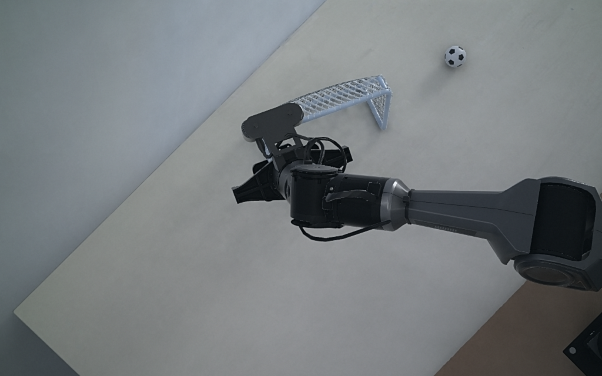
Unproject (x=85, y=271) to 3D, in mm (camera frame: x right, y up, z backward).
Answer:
(-316, -123, -1057)

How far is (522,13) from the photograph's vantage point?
1241 mm

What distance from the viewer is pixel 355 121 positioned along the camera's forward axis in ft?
3.796

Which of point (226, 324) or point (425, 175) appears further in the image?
point (425, 175)

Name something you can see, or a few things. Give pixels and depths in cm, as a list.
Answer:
- goal (368, 96): 103.1 cm

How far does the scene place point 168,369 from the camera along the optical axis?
3.288ft

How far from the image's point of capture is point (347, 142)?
1.142m

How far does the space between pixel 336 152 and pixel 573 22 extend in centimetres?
55.8

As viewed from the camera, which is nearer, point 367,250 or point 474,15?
point 367,250

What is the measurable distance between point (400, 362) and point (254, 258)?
259 millimetres

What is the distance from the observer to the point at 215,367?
1.003 meters

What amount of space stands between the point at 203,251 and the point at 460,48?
52.7 centimetres

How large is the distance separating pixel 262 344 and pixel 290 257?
13.4 cm

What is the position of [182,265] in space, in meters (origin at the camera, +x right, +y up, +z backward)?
(-0.175, -0.114, -1.061)

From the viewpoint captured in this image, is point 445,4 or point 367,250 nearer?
point 367,250

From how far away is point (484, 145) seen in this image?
3.744ft

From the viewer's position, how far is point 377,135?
1.147 m

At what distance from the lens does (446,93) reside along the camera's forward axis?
3.865 feet
